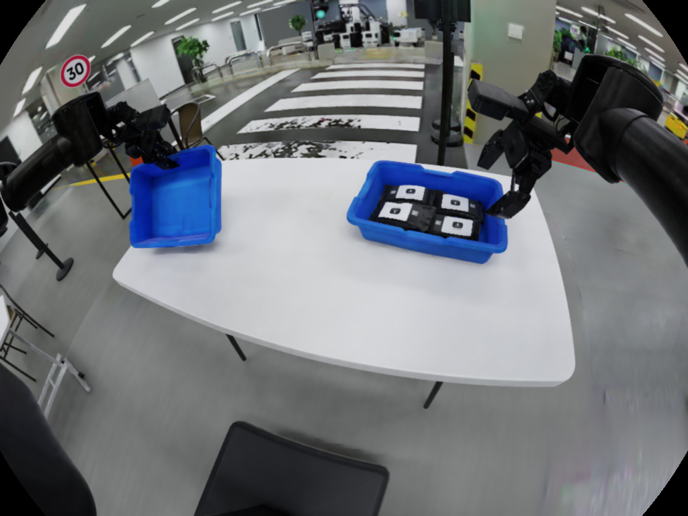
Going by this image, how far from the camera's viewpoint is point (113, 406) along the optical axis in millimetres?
1022

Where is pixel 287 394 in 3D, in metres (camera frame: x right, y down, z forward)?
(-0.249, 0.607, 1.085)

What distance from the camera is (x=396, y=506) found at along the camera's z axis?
2.377 feet

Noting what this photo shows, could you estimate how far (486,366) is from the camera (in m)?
0.378

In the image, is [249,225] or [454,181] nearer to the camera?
[454,181]

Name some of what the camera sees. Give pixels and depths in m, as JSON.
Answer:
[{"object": "chair", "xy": [187, 131], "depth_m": 1.893}, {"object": "black packet", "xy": [410, 194], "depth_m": 0.605}, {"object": "blue bin", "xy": [193, 203], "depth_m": 0.645}]

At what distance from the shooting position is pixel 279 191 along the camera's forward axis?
29.41 inches

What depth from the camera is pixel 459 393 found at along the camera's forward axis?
3.270ft

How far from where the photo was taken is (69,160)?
0.292 m

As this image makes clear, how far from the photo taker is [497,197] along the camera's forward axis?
53.2 centimetres

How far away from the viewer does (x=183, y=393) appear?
1.098 meters

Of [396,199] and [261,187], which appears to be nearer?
[396,199]

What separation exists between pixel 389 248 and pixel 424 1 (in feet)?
5.194

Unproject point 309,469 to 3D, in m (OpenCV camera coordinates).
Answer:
(-0.108, 0.659, 0.661)

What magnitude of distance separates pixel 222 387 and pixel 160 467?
0.585m

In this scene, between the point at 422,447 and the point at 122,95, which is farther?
the point at 122,95

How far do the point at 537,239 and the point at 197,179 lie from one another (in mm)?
875

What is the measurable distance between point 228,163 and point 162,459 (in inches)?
56.03
